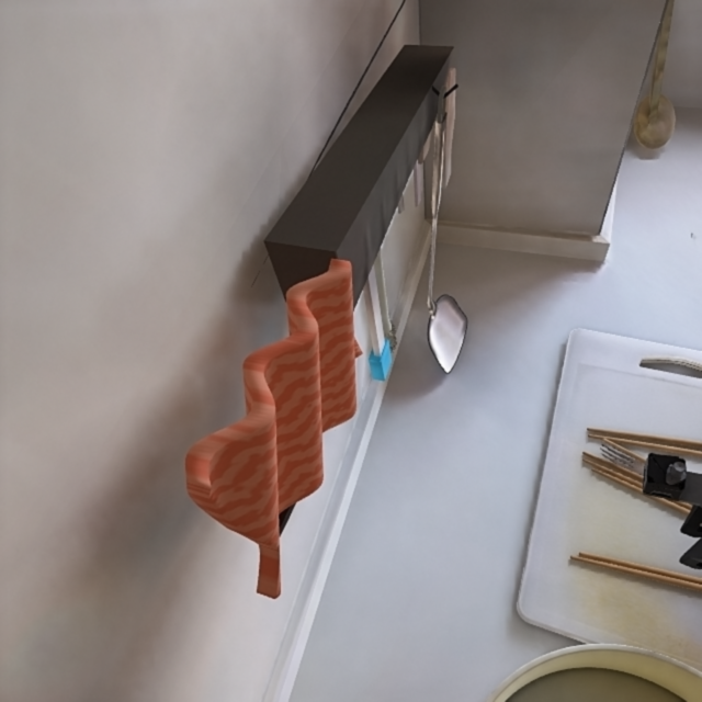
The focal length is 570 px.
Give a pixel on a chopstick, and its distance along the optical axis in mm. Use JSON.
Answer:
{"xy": [676, 576], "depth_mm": 588}

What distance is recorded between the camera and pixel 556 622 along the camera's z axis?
58.2cm

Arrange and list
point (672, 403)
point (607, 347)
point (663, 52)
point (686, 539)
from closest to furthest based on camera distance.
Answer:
1. point (686, 539)
2. point (672, 403)
3. point (607, 347)
4. point (663, 52)

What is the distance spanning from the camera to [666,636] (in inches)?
22.13

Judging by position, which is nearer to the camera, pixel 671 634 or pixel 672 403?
pixel 671 634

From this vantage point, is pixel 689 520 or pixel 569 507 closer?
pixel 689 520

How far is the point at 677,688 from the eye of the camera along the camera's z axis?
1.690 feet

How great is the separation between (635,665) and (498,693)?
0.136 m

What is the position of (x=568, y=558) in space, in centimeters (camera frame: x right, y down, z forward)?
(23.7, 22.7, 61.6)

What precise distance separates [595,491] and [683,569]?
0.113m

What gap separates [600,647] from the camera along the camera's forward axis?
0.503m

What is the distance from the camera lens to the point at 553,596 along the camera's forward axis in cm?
59.6

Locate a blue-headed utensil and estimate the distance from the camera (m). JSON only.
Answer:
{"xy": [378, 351], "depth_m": 0.504}

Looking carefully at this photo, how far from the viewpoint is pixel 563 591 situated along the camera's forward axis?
1.961ft

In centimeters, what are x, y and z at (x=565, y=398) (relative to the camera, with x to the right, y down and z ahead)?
(27.7, 6.2, 73.1)

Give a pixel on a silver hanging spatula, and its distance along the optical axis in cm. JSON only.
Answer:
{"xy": [449, 341], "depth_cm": 78.7}

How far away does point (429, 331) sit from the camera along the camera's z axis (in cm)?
74.3

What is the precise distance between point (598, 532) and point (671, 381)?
0.235 metres

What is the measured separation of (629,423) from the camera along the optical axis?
700 mm

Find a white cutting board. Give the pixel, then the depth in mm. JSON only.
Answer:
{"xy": [547, 598], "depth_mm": 596}

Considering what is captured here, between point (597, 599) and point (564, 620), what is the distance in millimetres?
42
